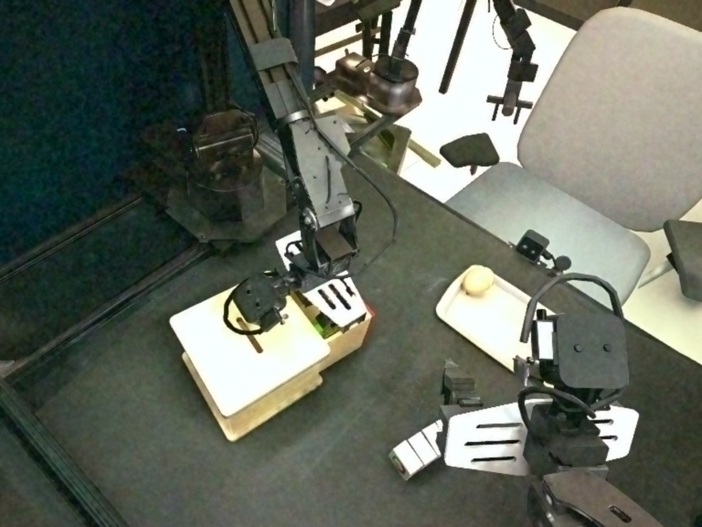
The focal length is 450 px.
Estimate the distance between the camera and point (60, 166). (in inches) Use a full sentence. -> From where the picture was taken, point (60, 166) is about 27.8 in away.
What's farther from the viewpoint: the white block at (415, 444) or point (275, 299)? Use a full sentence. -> Between the white block at (415, 444) and point (275, 299), the more distant from the lens is the white block at (415, 444).
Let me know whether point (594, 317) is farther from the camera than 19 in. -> Nope.
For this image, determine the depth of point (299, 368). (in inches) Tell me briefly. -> The depth of point (299, 368) is 21.5 in.
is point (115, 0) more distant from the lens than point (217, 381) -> Yep.
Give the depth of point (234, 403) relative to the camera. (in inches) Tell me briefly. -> The range from the camera to point (234, 403) is 20.1 in.
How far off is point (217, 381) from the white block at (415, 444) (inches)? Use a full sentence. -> The distance of the white block at (415, 444) from point (217, 381) is about 10.5 in.
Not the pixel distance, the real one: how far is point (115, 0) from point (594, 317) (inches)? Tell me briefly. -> The estimated distance from point (594, 317) to point (115, 0) is 30.8 in.
